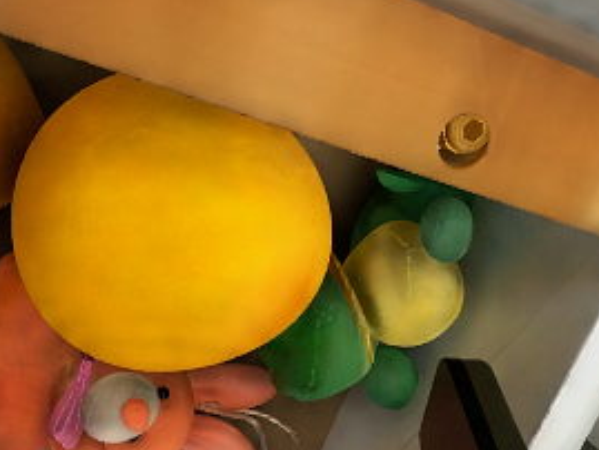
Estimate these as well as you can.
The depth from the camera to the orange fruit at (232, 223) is 120 millimetres.
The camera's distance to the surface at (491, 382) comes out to 105 millimetres.
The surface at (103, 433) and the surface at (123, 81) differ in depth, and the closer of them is the surface at (123, 81).
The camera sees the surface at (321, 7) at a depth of 92 millimetres.
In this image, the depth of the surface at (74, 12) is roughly 82 millimetres.
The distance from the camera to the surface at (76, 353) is 174 millimetres.
